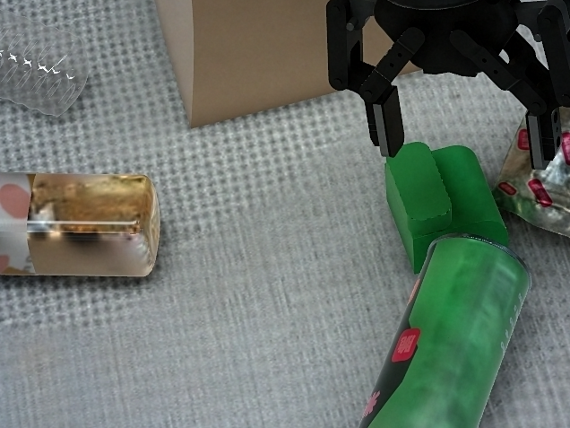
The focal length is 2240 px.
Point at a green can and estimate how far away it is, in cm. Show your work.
Location: (462, 366)
Opposite edges: (399, 323), (500, 362)
Size in the image = √((500 - 399)² + (362 - 323)²) = 108 px
Real size ≈ 6.4 cm
Distance from the camera = focal length × real size / size in the image = 2240 × 6.4 / 108 = 132.7 cm
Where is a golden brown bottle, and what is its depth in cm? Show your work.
Location: (39, 211)
Opposite edges: (79, 275), (80, 174)
Size in the image = √((80 - 79)² + (275 - 174)²) = 101 px
Real size ≈ 6.4 cm
Distance from the camera = focal length × real size / size in the image = 2240 × 6.4 / 101 = 141.9 cm
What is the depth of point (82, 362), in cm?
139.0
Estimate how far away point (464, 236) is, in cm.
135.4
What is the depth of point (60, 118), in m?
1.51
